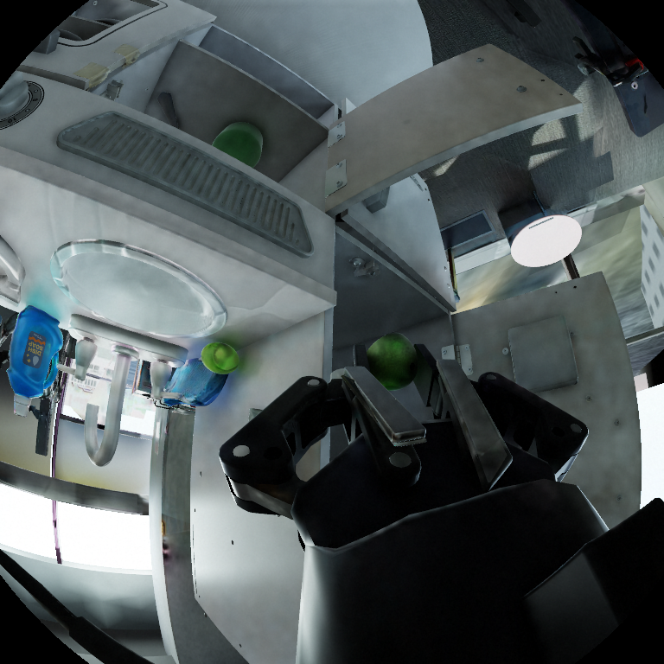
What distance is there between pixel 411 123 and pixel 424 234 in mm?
200

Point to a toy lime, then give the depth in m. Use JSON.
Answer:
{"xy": [219, 354], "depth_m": 0.266}

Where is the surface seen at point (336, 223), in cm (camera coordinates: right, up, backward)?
(1.1, 25.2, -62.6)

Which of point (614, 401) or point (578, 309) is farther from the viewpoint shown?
point (578, 309)

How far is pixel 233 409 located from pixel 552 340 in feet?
1.24

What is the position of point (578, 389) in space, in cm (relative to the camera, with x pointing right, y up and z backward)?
(30.5, -7.1, -25.2)

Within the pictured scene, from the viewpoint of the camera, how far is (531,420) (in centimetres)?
9.2

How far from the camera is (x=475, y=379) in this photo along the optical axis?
0.35m

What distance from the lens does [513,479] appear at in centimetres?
6.3

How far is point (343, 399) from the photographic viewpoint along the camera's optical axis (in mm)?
116

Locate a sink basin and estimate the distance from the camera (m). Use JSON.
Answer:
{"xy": [111, 284], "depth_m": 0.223}

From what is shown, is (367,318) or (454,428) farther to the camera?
(367,318)

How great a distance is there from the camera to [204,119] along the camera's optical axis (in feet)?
0.90

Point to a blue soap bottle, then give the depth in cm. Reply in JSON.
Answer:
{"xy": [30, 350], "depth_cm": 18.7}

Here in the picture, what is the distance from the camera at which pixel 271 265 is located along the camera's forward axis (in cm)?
16.8

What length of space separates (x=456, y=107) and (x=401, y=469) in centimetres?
26.2

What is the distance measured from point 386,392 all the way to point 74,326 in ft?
1.04

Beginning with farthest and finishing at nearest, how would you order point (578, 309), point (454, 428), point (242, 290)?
point (578, 309), point (242, 290), point (454, 428)

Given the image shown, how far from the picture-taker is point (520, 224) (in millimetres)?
1339

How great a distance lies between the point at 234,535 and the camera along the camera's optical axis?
0.22 metres
